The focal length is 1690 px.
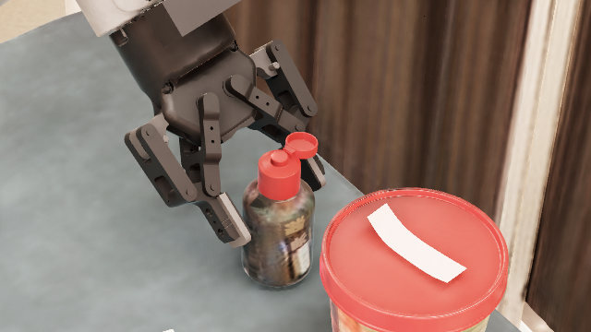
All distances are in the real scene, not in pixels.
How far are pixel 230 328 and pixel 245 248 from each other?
0.188 feet

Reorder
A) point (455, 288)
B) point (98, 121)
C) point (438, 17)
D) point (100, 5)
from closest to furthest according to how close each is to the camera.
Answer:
point (455, 288), point (100, 5), point (98, 121), point (438, 17)

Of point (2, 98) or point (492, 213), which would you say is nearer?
point (2, 98)

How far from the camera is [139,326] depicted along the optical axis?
3.788ft

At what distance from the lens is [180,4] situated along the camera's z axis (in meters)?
1.061

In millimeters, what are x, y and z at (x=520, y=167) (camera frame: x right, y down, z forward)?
(242, 1, 1821)

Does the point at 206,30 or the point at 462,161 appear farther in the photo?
the point at 462,161

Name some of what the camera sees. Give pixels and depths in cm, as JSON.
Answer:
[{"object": "white strip", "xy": [400, 234], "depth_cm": 104.3}, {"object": "dark bottle", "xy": [275, 206], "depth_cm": 113.7}]

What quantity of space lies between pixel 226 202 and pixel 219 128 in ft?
0.163

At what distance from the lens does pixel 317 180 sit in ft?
3.850

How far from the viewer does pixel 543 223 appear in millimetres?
1859

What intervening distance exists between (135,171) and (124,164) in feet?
0.037

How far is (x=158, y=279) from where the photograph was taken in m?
1.187

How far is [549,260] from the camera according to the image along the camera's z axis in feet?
6.141

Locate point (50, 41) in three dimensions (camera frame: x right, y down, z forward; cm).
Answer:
(-20.1, -10.2, 138.6)

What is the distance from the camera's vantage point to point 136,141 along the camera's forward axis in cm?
111.2

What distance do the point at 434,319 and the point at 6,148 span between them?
43.2cm

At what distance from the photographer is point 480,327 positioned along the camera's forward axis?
3.406 feet
